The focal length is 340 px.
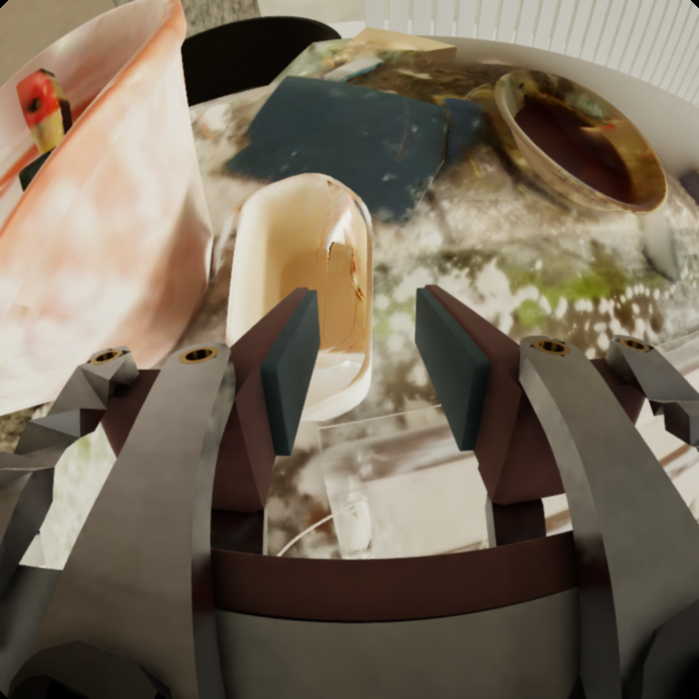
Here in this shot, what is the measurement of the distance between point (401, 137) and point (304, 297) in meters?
0.209

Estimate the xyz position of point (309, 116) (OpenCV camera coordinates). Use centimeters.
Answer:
(-3.4, -20.2, 24.1)

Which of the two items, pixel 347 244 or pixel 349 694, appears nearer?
pixel 349 694

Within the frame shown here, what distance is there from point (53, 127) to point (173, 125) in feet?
0.446

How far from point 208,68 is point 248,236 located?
0.822 meters

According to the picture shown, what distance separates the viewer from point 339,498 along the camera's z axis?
0.522 feet

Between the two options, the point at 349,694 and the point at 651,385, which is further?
the point at 651,385

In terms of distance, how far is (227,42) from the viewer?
51.4 cm

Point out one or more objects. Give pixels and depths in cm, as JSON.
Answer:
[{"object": "paintbrush", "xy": [56, 123], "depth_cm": 11.9}, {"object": "wooden block", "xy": [435, 52], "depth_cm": 25.0}, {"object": "small white strip", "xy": [365, 66], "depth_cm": 25.2}, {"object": "dark blue square", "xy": [394, 159], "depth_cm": 22.4}, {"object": "brown round container", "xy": [580, 148], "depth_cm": 21.8}]

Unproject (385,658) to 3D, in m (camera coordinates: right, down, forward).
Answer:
(0.002, 0.018, 0.013)

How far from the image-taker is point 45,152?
4.93 inches

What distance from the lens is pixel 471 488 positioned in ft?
0.522

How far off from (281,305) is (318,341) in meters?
0.025

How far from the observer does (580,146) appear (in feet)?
0.717

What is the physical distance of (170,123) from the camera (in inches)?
3.59

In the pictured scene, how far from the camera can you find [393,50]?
0.816ft

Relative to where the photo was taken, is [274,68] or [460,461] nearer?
[460,461]

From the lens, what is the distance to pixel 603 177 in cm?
21.0
